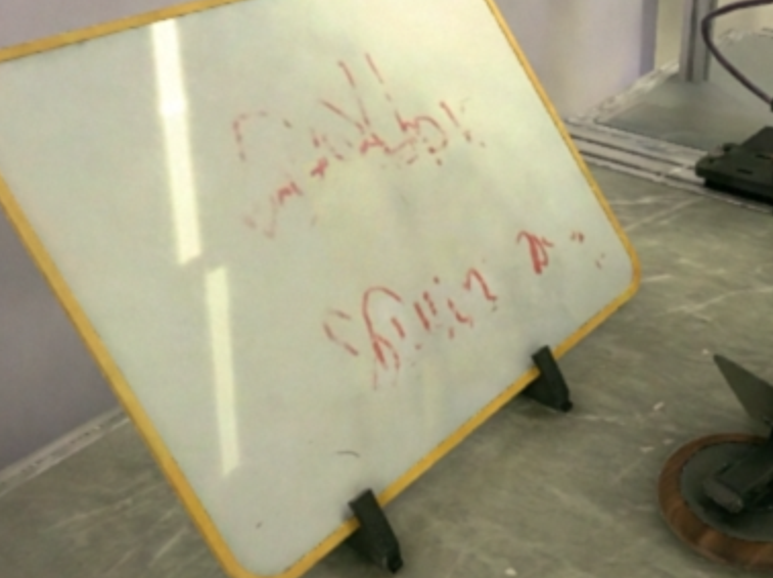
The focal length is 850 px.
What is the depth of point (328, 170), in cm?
47.9
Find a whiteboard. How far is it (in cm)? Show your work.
Location: (297, 186)
Edges: (186, 3), (455, 445)
Apparent span = √((455 - 186)² + (445 - 3)²) = 517 px
Physical span ≈ 28.1 cm
Depth = focal length × physical span / apparent span = 850 × 28.1 / 517 = 46.2 cm
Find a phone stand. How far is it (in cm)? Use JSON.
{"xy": [741, 491], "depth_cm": 43.5}
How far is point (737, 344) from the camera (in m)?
0.585
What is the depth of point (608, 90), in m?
1.024
